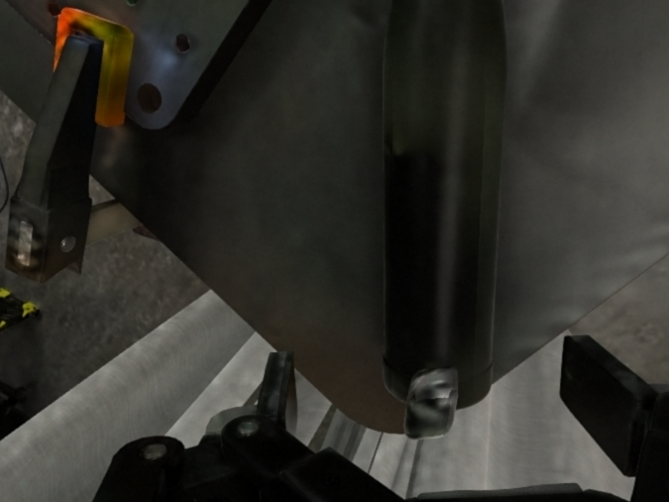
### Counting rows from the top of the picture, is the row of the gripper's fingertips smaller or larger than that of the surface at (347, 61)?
larger

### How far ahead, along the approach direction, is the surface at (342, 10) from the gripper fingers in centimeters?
5.5 cm

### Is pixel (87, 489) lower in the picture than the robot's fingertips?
yes

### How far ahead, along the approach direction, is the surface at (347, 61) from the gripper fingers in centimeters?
5.5 cm

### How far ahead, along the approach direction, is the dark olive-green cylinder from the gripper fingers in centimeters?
0.7 cm

